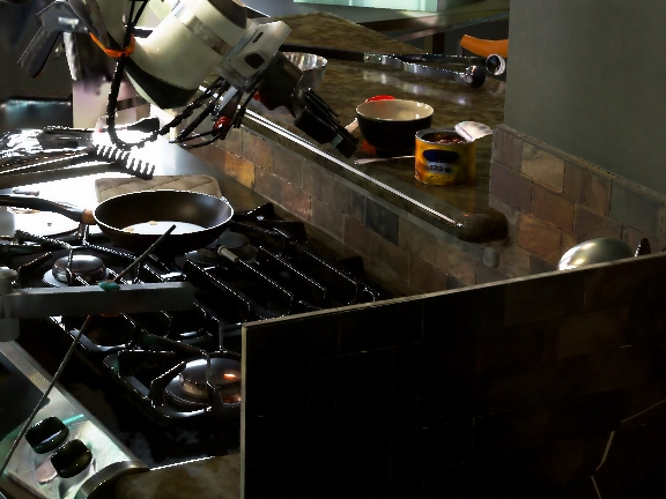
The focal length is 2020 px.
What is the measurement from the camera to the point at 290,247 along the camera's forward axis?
114.88 inches

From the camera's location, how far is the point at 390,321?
2041mm

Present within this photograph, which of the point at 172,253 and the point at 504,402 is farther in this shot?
the point at 172,253

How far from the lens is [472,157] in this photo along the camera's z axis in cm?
280.9

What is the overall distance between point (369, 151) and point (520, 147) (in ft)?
1.247

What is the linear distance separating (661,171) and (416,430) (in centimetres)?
50.8

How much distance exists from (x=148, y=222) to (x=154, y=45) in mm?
341

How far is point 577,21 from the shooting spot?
250.3cm

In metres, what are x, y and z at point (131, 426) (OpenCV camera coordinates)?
(-0.243, 0.214, 2.443)

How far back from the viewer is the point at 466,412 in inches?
83.69

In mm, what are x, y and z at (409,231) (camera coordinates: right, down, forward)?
(111, -26, 2910)

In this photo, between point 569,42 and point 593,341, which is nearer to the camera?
point 593,341

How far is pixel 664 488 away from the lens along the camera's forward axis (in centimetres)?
230.1

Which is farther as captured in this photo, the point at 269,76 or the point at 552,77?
the point at 269,76

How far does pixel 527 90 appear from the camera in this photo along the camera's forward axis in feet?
8.595

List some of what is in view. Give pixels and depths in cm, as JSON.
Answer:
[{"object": "stove knob", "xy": [71, 466], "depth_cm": 237.0}, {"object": "opened tin can", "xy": [428, 165], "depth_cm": 280.0}, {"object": "frying pan", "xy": [214, 220], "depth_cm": 295.7}]

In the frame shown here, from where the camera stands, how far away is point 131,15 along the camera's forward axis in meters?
2.636

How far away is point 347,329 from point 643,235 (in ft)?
1.794
